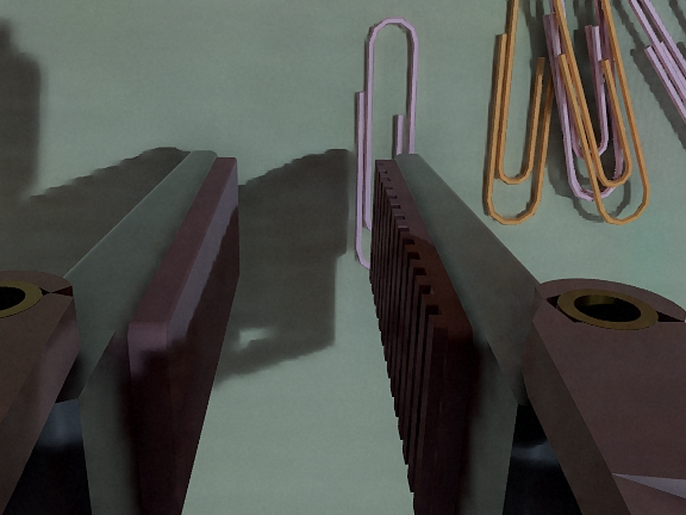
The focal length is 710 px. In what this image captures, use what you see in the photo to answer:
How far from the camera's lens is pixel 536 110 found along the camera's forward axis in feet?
0.421

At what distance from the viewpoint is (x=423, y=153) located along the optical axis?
5.21 inches

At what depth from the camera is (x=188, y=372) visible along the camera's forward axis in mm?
65

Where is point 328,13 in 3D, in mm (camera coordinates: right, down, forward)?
(-3, -42, 122)

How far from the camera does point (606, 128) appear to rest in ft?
0.419

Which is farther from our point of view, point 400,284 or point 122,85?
point 122,85

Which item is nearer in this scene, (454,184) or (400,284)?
(400,284)

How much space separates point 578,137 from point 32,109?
0.319 ft

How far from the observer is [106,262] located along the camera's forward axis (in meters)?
0.064

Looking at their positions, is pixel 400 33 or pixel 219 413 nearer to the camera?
pixel 400 33

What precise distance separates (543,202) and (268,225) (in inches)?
2.06

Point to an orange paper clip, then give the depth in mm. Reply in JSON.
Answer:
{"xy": [607, 10], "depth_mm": 118}

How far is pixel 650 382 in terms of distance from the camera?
38mm

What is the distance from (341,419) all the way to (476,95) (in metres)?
0.072

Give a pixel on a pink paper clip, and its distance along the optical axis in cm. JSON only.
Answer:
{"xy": [412, 117], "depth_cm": 12.8}

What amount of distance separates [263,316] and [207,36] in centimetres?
5.5

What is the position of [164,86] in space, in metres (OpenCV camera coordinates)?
(-0.032, -0.030, 0.126)

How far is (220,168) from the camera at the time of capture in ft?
0.326

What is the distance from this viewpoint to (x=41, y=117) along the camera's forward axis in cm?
12.6
